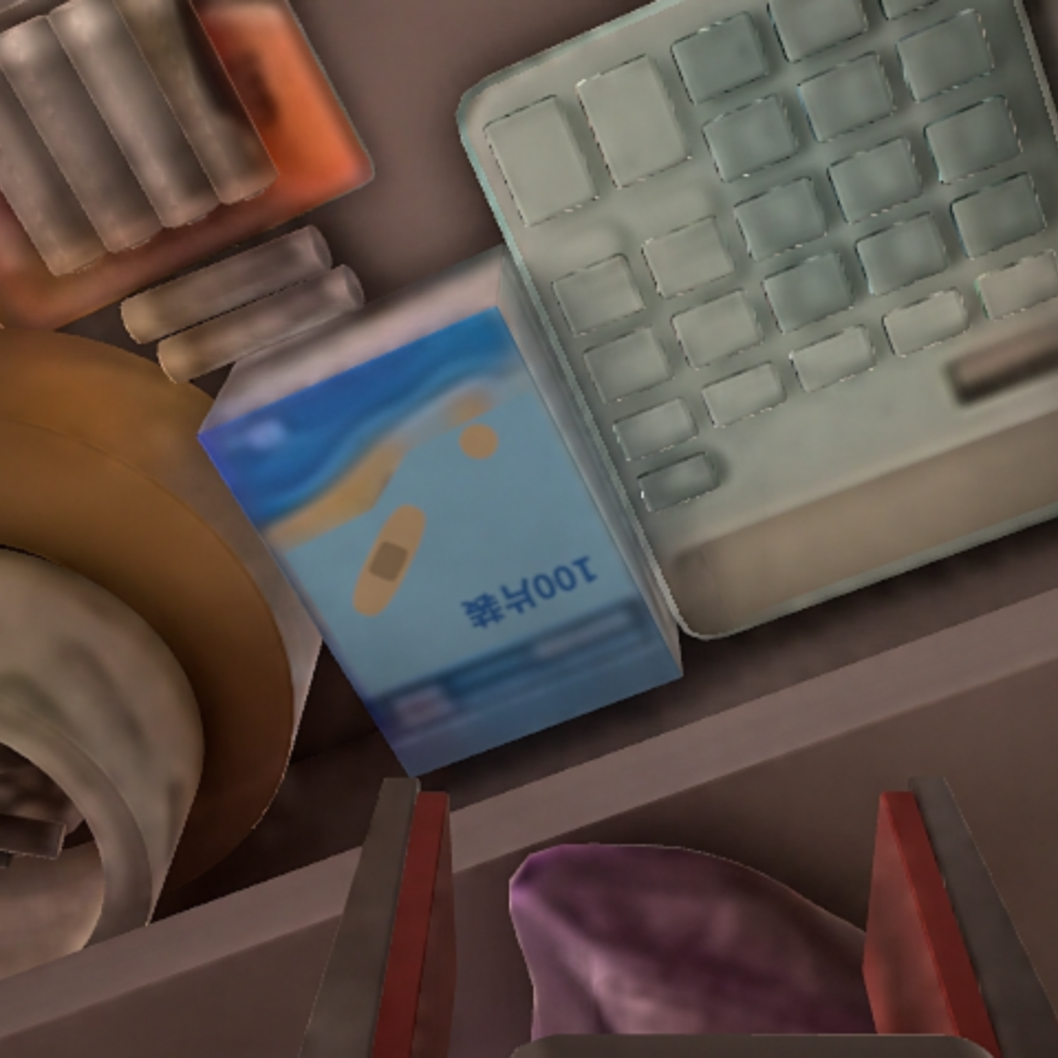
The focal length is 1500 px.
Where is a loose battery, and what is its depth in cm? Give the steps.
Location: (254, 263)
Endpoints: (125, 325), (328, 244)
Apparent size = √((328 - 125)² + (325 - 244)²) = 219 px
Actual size ≈ 5.0 cm
Depth = focal length · actual size / apparent size = 1500 · 5.0 / 219 = 34.2 cm
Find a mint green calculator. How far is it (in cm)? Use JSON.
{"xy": [904, 314], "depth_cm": 32.6}
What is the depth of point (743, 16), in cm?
30.6
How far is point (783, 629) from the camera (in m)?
0.36
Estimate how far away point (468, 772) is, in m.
0.37
